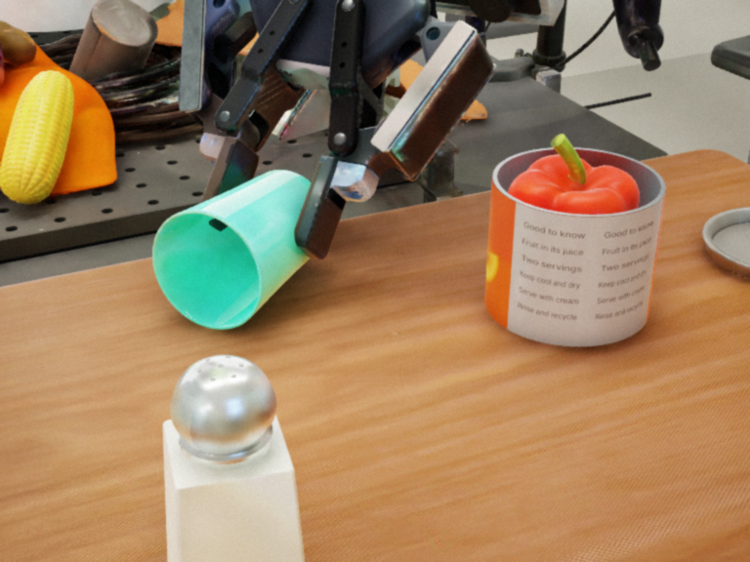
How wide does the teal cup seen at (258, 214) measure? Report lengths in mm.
56 millimeters
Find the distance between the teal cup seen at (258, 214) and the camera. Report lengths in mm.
429 millimeters
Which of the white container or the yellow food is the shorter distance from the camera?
the white container
